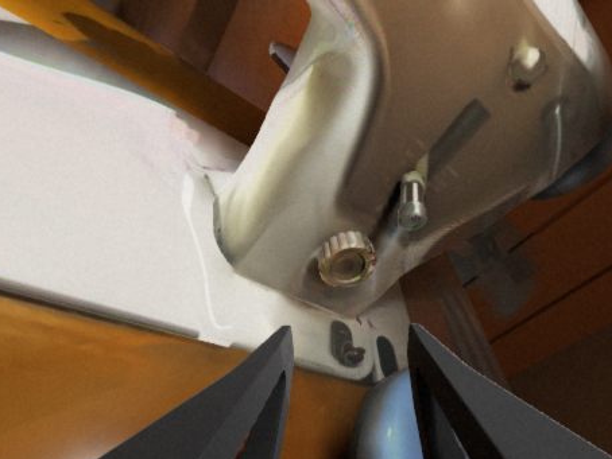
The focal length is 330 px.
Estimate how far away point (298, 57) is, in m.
0.154
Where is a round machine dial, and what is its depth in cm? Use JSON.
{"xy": [344, 267], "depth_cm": 16.4}
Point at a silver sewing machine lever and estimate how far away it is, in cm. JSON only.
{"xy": [409, 189], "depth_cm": 13.9}
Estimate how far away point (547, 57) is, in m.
0.124
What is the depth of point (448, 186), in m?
0.155
